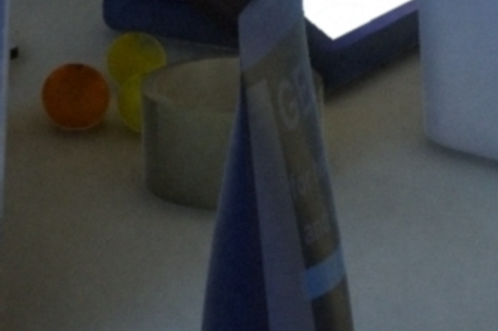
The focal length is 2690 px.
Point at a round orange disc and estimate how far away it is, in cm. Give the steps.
Position in the image: (66, 105)
Edges: (41, 96), (109, 96)
Size in pixels = 109 - 41 = 68 px
True size: about 3.5 cm
Depth = focal length * true size / size in pixels = 2690 * 3.5 / 68 = 138.5 cm
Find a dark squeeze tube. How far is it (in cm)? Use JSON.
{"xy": [269, 297], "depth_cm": 93.6}
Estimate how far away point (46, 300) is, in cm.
119.0
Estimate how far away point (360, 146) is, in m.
1.376
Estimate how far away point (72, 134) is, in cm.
139.4
